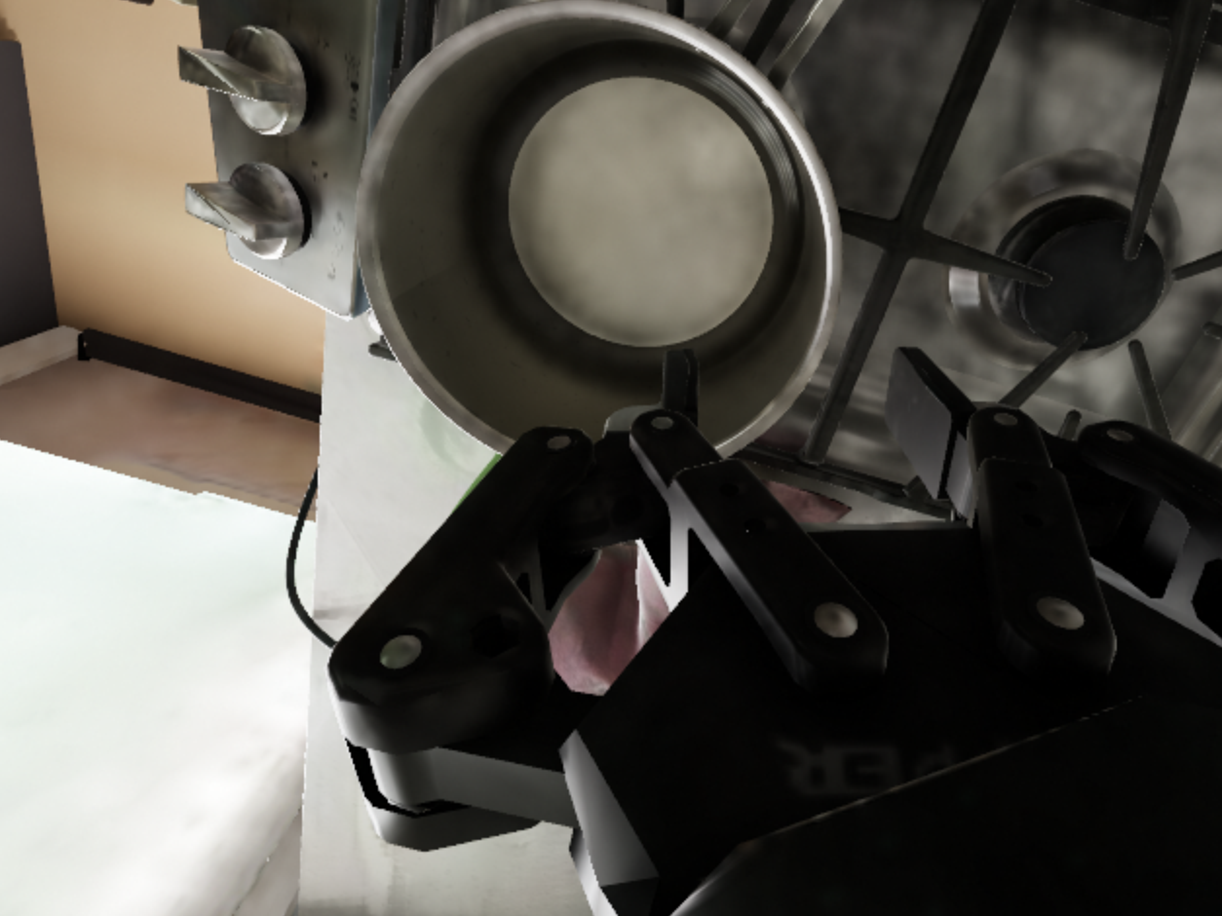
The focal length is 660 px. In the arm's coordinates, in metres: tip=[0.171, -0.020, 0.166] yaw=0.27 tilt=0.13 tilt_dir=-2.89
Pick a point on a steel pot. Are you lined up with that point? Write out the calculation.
Steel pot: pixel (554, 178)
Where the gripper would land: (773, 243)
Gap right in the image: about -0.105 m
Gap up in the image: about 0.028 m
Image right, in the arm's axes = (cos(yaw), sin(yaw)) = (cos(0.27), sin(0.27)) = (0.964, 0.267)
Image up, in the arm's axes = (-sin(yaw), cos(yaw)) = (-0.267, 0.964)
Move = gap right * image right + gap up * image up = -0.105 * (0.964, 0.267) + 0.028 * (-0.267, 0.964) = (-0.109, -0.001) m
Target = tip + move = (0.171, -0.020) + (-0.109, -0.001) = (0.062, -0.021) m
Distance to move = sqrt((-0.109)^2 + (-0.001)^2) = 0.109 m
Lined up (within 0.02 m)? 0.109 >= 0.02, so no
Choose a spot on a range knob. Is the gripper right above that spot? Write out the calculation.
Range knob: pixel (275, 75)
Where the gripper would land: (773, 243)
Gap right in the image: about -0.244 m
Gap up in the image: about 0.073 m
Image right, in the arm's axes = (cos(yaw), sin(yaw)) = (cos(0.27), sin(0.27)) = (0.964, 0.267)
Image up, in the arm's axes = (-sin(yaw), cos(yaw)) = (-0.267, 0.964)
Move = gap right * image right + gap up * image up = -0.244 * (0.964, 0.267) + 0.073 * (-0.267, 0.964) = (-0.255, 0.005) m
Target = tip + move = (0.171, -0.020) + (-0.255, 0.005) = (-0.084, -0.015) m
Distance to move = sqrt((-0.255)^2 + 0.005^2) = 0.255 m
Lined up (within 0.02 m)? 0.255 >= 0.02, so no
